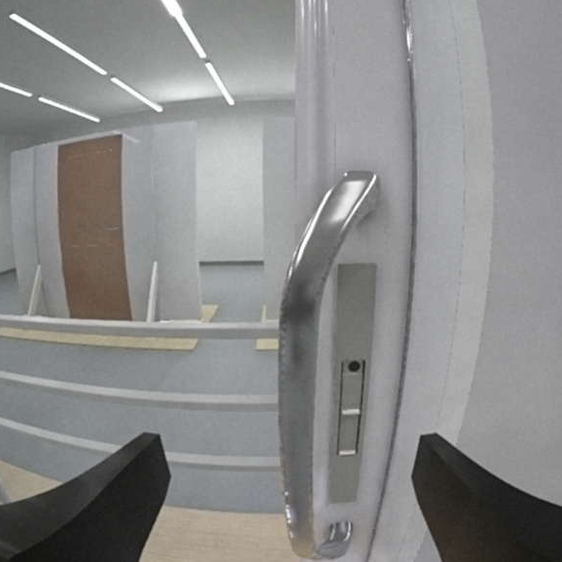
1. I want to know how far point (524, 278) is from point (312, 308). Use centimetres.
Best guess: 18.1 cm.
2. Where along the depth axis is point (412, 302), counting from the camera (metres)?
About 0.218 m.
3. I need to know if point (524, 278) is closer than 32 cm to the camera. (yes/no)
Yes
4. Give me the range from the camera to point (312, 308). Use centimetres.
Approximately 16.3 cm.
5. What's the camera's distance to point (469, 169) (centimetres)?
19.6 cm, roughly.
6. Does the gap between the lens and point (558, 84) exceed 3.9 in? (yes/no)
Yes
